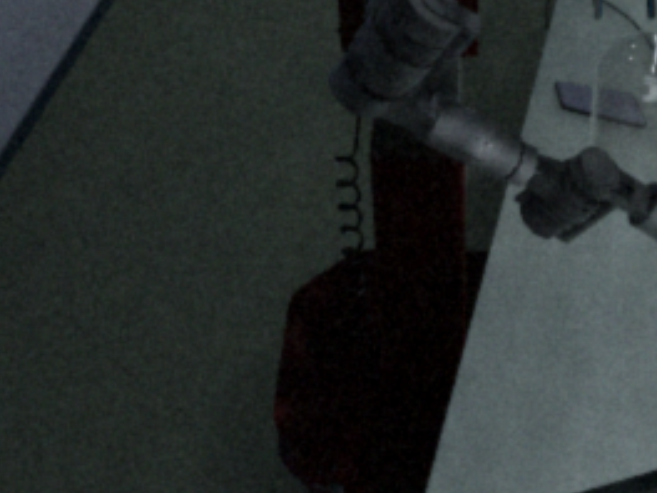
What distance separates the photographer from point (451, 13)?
58.76 inches

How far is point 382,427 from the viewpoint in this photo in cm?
241.1

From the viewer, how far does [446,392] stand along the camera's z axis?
7.987 ft

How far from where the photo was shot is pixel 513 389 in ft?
6.237

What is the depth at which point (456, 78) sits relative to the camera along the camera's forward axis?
77.15 inches

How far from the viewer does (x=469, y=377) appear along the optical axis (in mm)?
1921

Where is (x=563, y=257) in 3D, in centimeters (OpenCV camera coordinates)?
(33.9, 1.7, 205.5)

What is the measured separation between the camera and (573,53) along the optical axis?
2.369 m

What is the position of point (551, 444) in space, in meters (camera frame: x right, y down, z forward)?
(0.285, 0.256, 1.837)

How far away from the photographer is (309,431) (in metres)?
2.416

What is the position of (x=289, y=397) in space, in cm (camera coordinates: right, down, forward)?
(-6.2, 25.3, 246.8)

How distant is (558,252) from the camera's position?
206.3 cm
